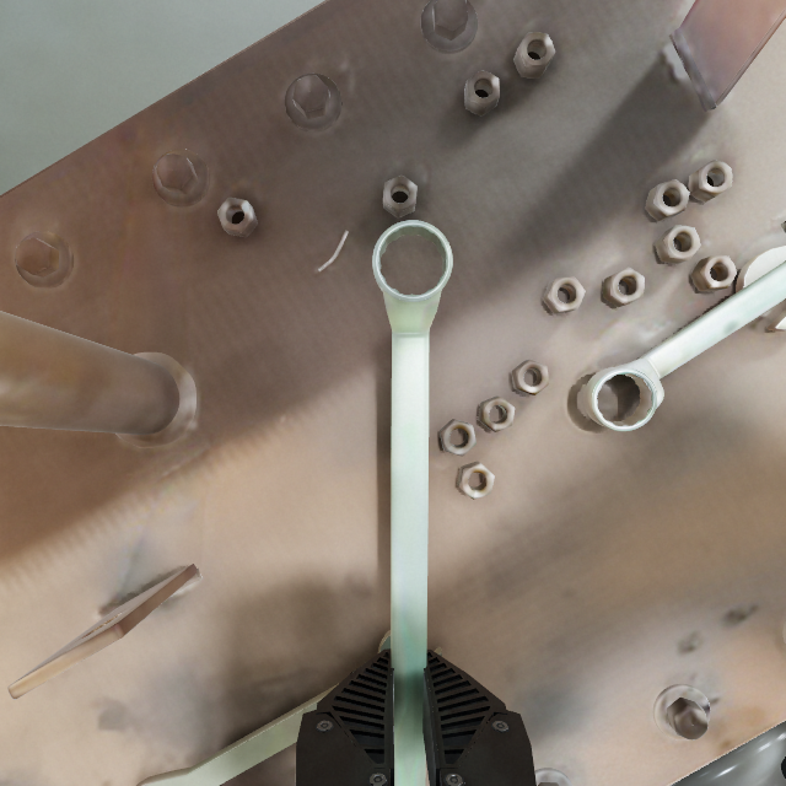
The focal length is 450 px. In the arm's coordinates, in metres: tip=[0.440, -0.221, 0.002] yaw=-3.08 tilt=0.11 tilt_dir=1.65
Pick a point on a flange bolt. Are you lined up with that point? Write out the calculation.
Flange bolt: pixel (687, 716)
Going straight down, the gripper lands at: (406, 655)
Gap right in the image ~ 0.123 m
Gap up in the image ~ -0.023 m
Image right, in the arm's axes = (cos(yaw), sin(yaw)) = (cos(-3.08), sin(-3.08)) = (-0.998, -0.062)
Image up, in the arm's axes = (-sin(yaw), cos(yaw)) = (0.062, -0.998)
Move = gap right * image right + gap up * image up = 0.123 * (-0.998, -0.062) + (-0.023) * (0.062, -0.998) = (-0.124, 0.015) m
Target = tip + move = (0.440, -0.221) + (-0.124, 0.015) = (0.316, -0.206) m
Length of the move = sqrt((-0.124)**2 + 0.015**2) = 0.125 m
Lined up (within 0.02 m)? 0.125 >= 0.02, so no
